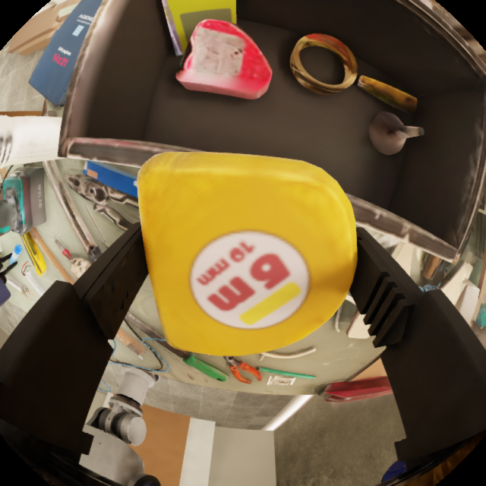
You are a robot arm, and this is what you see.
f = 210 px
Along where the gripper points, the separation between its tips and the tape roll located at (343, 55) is 22 cm.
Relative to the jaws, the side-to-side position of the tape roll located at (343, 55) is 12 cm to the right.
